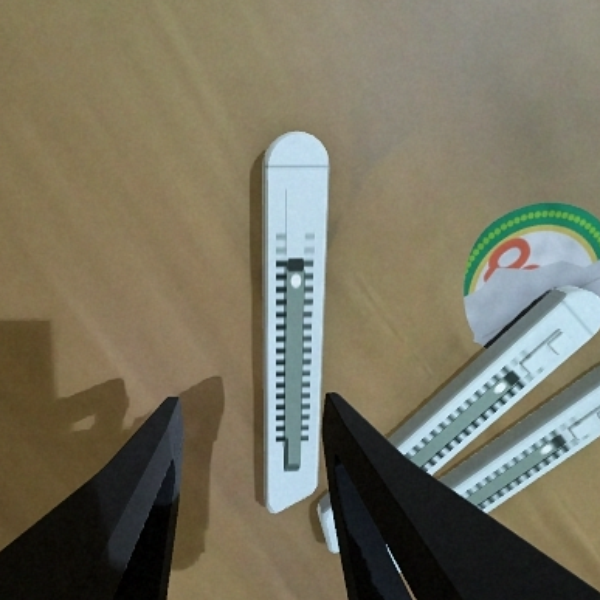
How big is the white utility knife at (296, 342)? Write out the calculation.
Real span ≈ 14.7 cm
Endpoints: (296, 131), (296, 502)
Span in the image = 502 - 131 = 371 px
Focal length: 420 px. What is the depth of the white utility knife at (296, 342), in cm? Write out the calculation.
Depth = focal length · real span / span in the image = 420 · 14.7 / 371 = 16.6 cm
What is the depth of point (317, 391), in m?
0.17
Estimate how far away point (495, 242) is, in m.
0.17
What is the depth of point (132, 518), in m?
0.06
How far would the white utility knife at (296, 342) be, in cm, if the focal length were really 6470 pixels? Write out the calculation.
Depth = focal length · real span / span in the image = 6470 · 14.7 / 371 = 256.4 cm
